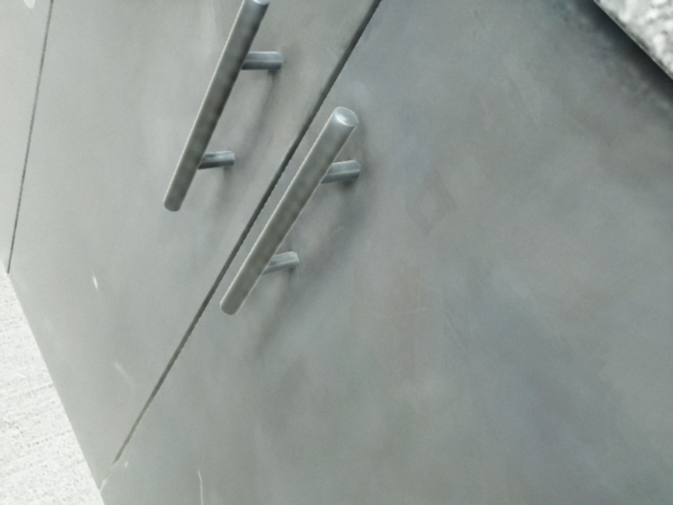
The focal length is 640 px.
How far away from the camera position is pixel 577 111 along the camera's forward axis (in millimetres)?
227

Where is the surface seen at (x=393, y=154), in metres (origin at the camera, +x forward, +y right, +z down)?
(0.296, 0.026, -0.045)

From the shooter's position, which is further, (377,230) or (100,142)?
(100,142)

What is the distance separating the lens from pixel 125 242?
540 mm

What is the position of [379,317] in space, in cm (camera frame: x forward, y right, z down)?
(32.6, 2.2, 3.3)

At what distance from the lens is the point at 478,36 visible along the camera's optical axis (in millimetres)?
250

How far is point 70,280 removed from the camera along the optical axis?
66.3 centimetres

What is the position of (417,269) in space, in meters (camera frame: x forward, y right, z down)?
(0.299, 0.038, 0.008)

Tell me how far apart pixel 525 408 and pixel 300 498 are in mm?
203

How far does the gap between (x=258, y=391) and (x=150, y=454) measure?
0.23 meters

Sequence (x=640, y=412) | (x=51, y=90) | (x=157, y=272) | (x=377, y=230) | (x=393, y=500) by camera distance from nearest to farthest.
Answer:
1. (x=640, y=412)
2. (x=377, y=230)
3. (x=393, y=500)
4. (x=157, y=272)
5. (x=51, y=90)

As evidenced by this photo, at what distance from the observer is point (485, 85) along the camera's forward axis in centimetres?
25.3

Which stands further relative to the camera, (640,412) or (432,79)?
(432,79)

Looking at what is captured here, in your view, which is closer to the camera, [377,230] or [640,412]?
[640,412]

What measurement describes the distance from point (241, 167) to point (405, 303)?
14.4 cm

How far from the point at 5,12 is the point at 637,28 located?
25.44 inches

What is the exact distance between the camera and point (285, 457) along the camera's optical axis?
42.0 cm

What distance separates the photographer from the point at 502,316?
0.27 m

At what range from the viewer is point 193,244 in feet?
1.49

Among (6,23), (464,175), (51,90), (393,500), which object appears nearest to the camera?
(464,175)

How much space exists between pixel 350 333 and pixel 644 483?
15.8 cm

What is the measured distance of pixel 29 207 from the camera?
717 mm

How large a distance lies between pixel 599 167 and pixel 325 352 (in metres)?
0.19
